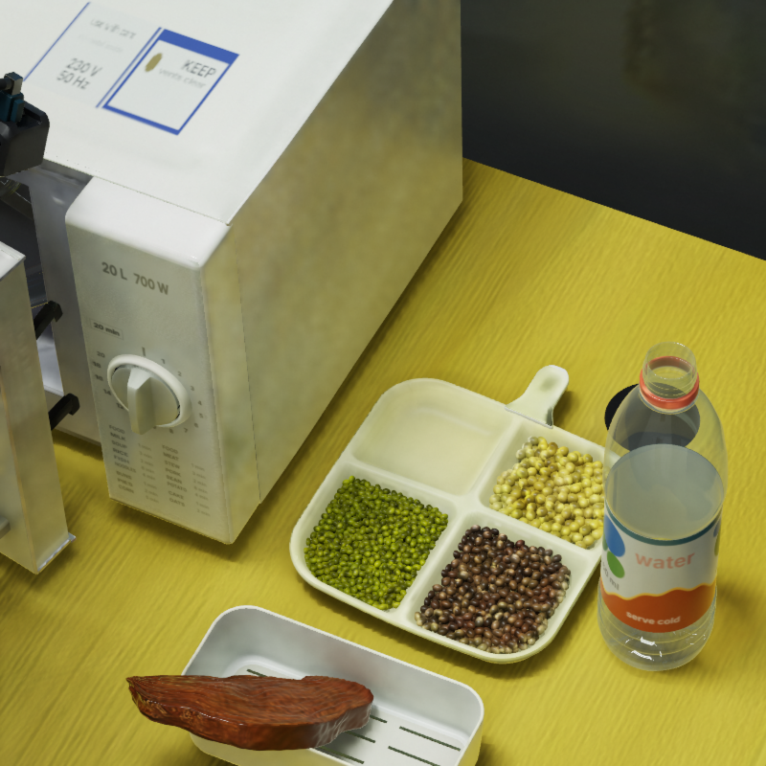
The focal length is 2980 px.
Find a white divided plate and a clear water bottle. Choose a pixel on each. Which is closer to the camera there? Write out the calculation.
White divided plate: pixel (428, 428), depth ≈ 172.1 cm
Clear water bottle: pixel (644, 595), depth ≈ 156.3 cm
Comparison: 156.3 < 172.1
Closer: clear water bottle
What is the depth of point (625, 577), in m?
1.560
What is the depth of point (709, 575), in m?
1.572
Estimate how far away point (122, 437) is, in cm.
160.8
